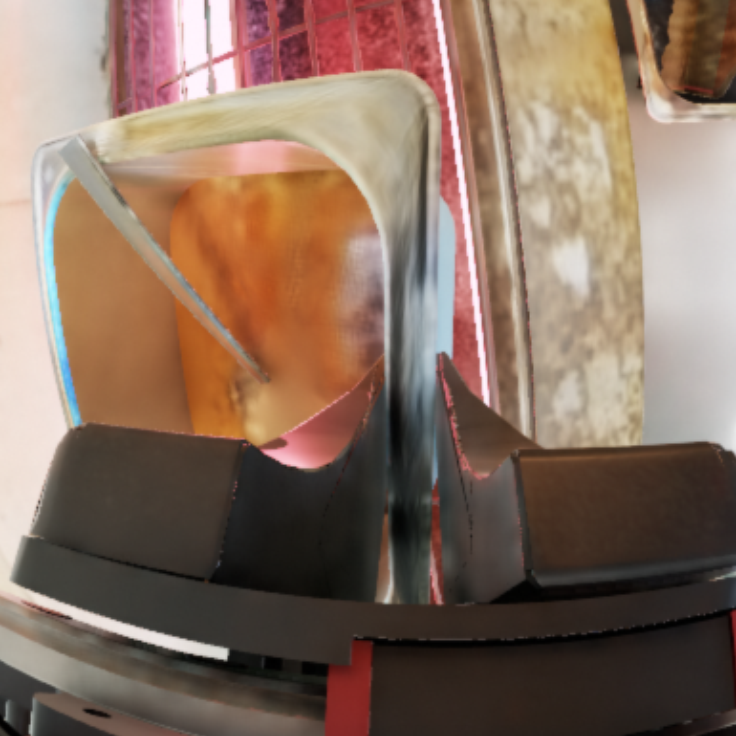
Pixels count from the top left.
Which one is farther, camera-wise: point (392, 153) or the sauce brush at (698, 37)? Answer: The sauce brush at (698, 37)
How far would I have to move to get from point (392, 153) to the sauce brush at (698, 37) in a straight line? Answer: 357 millimetres
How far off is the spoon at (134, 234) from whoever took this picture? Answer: 144 millimetres
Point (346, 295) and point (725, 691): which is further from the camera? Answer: Point (346, 295)
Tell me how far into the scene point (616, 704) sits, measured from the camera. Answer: 24 millimetres
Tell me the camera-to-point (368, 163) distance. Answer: 94 millimetres
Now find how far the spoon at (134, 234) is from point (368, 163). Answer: 91 millimetres
